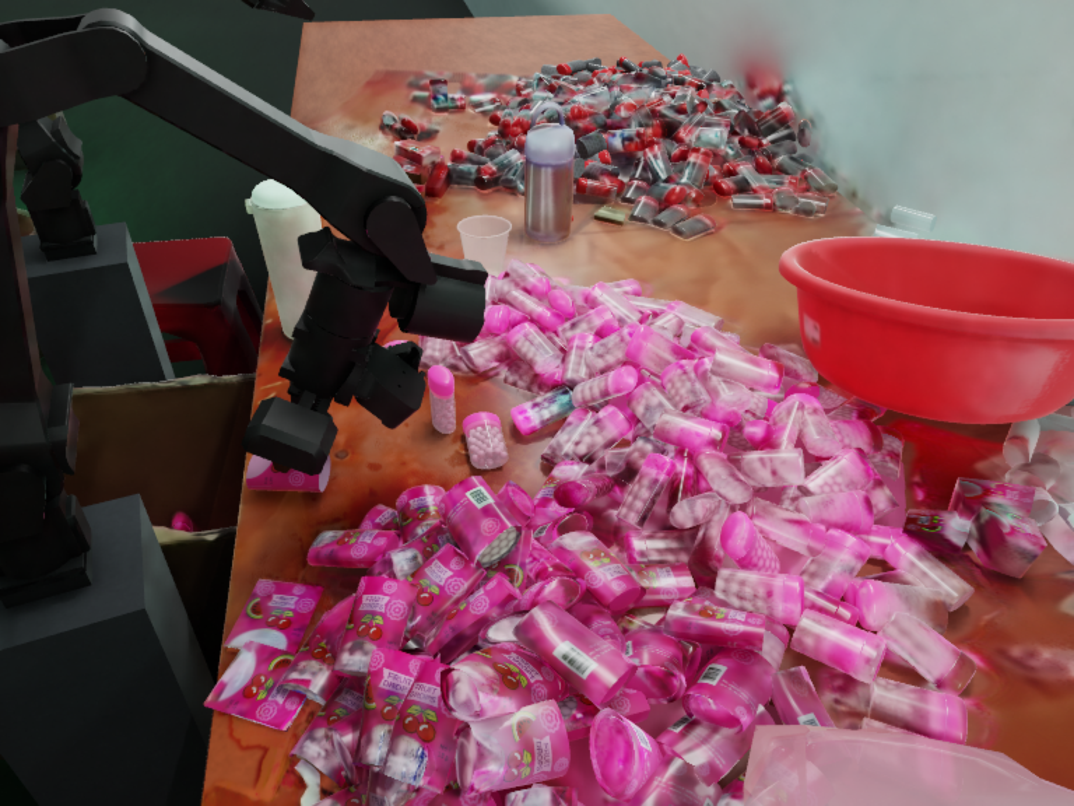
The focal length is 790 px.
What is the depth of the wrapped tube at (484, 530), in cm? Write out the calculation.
True size: about 6.8 cm
Opposite edges: (450, 488), (505, 555)
Size in pixels = sqrt((505 - 450)^2 + (555 - 488)^2) = 87 px
Distance from the camera = focal length * true size / size in pixels = 790 * 6.8 / 87 = 61.7 cm
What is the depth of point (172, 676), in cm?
67.5
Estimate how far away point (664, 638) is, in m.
0.554
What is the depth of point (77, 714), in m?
0.656
